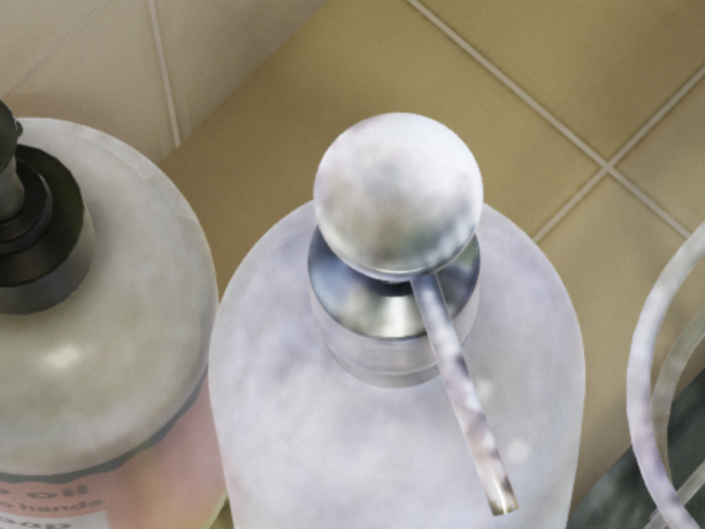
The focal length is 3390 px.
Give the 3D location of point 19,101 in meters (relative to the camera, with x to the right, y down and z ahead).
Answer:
(-0.066, -0.032, 0.673)

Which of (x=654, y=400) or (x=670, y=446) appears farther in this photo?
(x=670, y=446)

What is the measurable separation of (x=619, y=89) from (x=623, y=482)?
0.344 ft

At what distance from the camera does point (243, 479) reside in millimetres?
616

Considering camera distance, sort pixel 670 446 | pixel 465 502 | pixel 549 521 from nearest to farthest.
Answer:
pixel 465 502 → pixel 549 521 → pixel 670 446

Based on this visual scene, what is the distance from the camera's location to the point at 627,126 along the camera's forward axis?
765mm

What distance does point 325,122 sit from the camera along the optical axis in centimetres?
76.6

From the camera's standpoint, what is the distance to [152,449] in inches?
25.35

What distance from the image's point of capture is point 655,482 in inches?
23.89

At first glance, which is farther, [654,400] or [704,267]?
[704,267]

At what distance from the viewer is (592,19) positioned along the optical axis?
774 millimetres

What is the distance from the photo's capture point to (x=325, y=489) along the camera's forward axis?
1.964 feet

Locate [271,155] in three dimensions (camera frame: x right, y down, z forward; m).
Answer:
(-0.018, -0.025, 0.764)

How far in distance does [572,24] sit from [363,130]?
0.772 ft

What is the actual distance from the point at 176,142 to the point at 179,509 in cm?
10.5

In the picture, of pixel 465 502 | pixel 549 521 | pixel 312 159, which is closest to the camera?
pixel 465 502

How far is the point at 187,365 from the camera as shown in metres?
0.630

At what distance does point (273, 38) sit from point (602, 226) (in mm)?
85

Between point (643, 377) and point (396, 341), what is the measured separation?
0.064 m

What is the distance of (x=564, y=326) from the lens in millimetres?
610

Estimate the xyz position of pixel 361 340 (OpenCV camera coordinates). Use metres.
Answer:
(0.002, 0.013, 0.571)

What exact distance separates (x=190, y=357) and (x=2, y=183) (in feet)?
0.230
